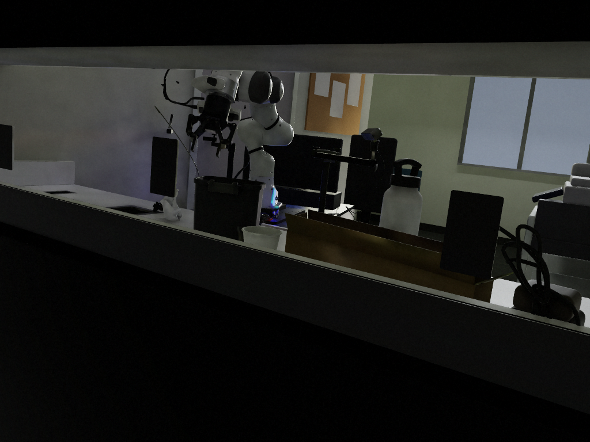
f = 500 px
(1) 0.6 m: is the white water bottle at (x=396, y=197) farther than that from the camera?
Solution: yes
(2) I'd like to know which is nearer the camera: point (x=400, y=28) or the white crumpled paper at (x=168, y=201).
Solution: point (x=400, y=28)
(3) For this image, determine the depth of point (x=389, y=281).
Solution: about 0.80 m
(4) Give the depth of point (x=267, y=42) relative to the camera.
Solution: about 0.86 m
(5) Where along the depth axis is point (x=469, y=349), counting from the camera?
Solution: about 0.72 m
